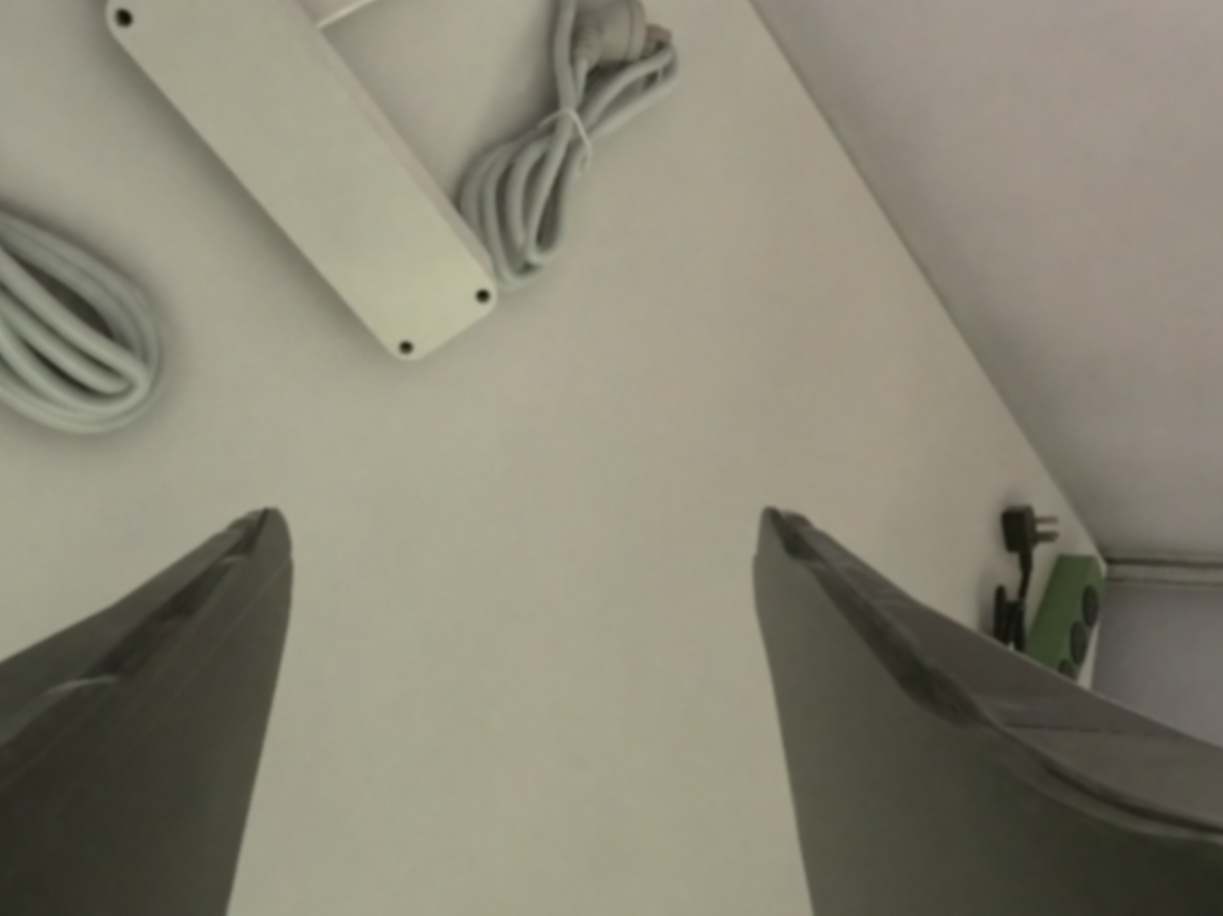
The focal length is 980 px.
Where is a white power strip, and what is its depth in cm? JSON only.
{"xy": [260, 49], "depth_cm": 31.5}
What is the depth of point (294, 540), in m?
0.362
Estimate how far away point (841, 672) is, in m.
0.102
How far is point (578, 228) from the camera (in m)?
0.482
